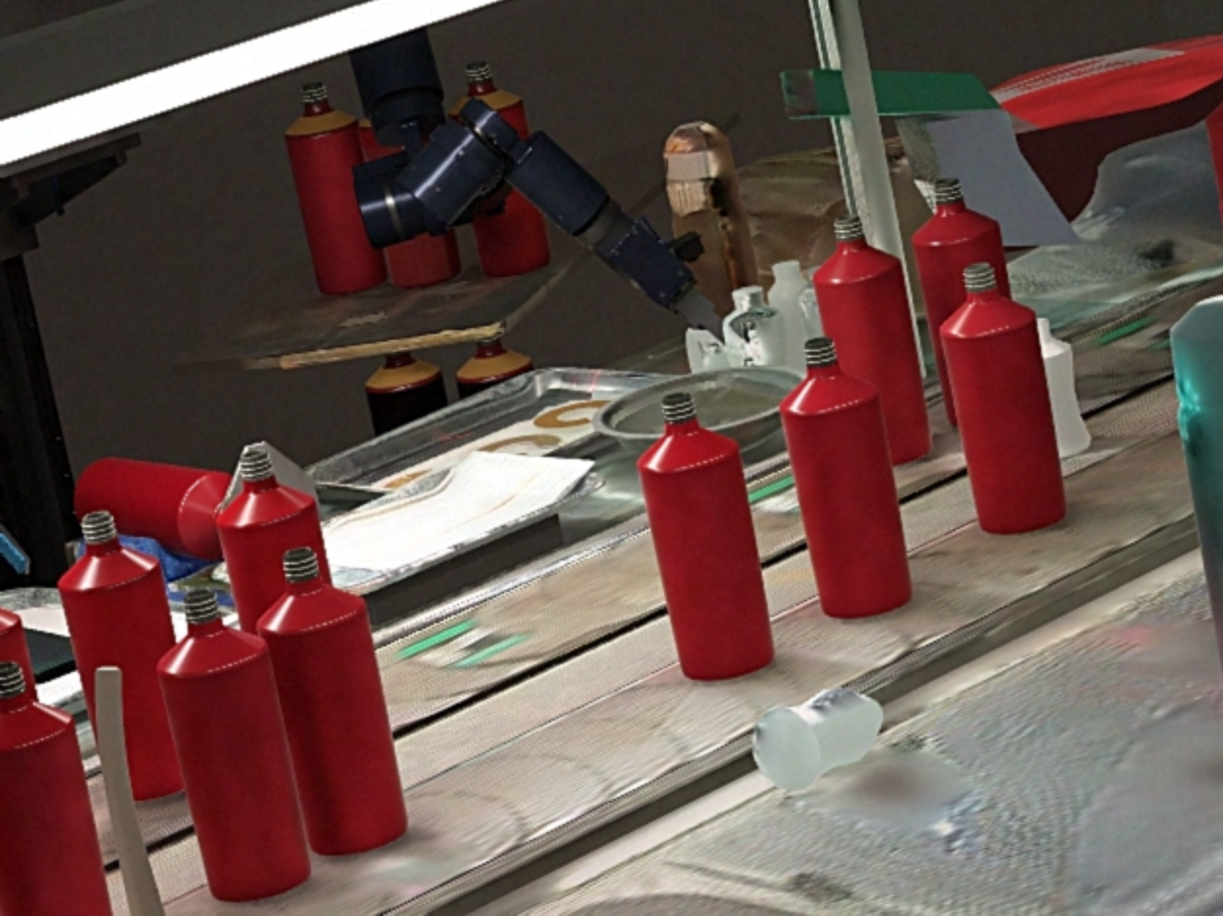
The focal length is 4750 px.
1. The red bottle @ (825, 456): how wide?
About 0.08 meters
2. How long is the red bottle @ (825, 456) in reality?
About 0.22 meters
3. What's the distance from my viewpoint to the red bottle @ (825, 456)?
About 3.62 meters
